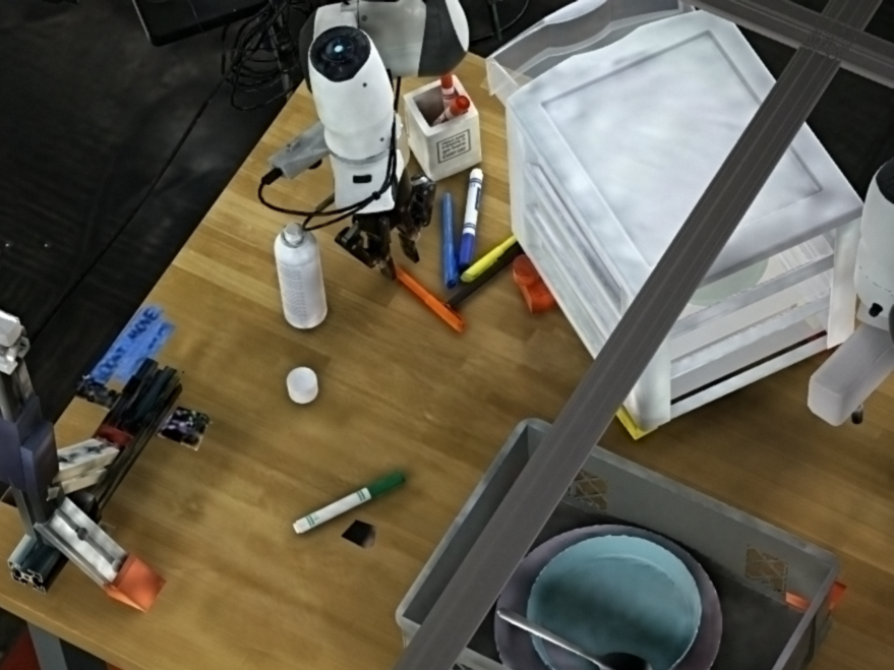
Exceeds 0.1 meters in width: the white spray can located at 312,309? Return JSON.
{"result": false}
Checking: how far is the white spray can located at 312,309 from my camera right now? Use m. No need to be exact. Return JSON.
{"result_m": 4.5}
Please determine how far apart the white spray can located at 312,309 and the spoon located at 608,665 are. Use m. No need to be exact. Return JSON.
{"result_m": 0.6}
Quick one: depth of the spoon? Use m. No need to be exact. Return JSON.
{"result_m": 4.2}
